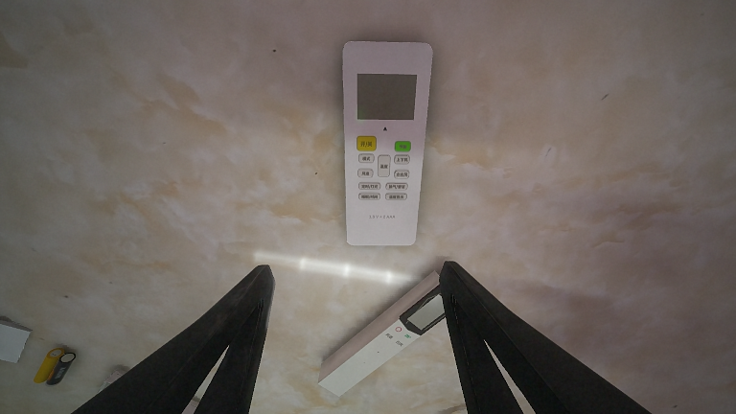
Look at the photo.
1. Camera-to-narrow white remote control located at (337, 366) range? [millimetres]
209
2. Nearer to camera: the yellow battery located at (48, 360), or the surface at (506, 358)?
surface at (506, 358)
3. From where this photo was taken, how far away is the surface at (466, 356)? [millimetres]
85
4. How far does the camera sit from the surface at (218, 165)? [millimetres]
166
